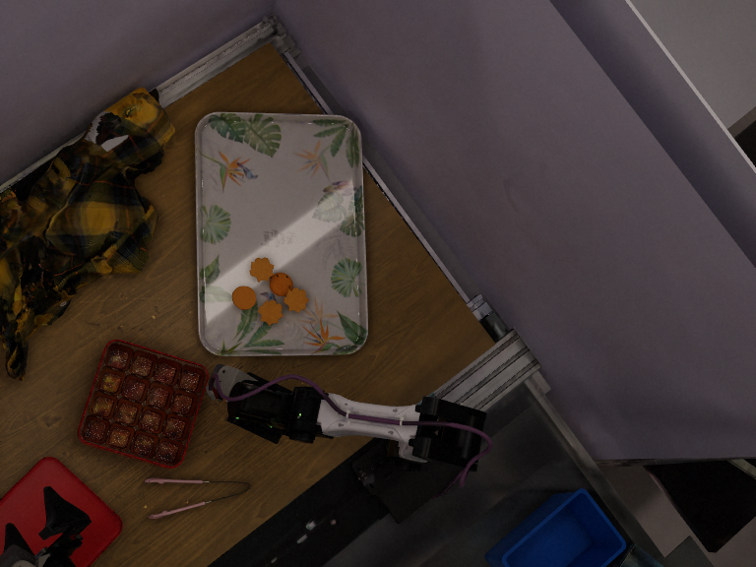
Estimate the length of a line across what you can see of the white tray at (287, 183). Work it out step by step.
Physical size ≈ 44.8 cm
Edge pixels: (279, 113), (283, 356)
Size in pixels = √((283 − 279)² + (356 − 113)²) = 243 px
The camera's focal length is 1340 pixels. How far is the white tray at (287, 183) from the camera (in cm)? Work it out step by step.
Distance from the camera = focal length × physical size / size in pixels = 1340 × 44.8 / 243 = 247.0 cm
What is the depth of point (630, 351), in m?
2.11
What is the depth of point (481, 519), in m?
2.44
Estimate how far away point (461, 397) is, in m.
2.47
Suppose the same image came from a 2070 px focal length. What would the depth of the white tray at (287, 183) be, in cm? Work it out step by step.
Distance from the camera = focal length × physical size / size in pixels = 2070 × 44.8 / 243 = 381.6 cm
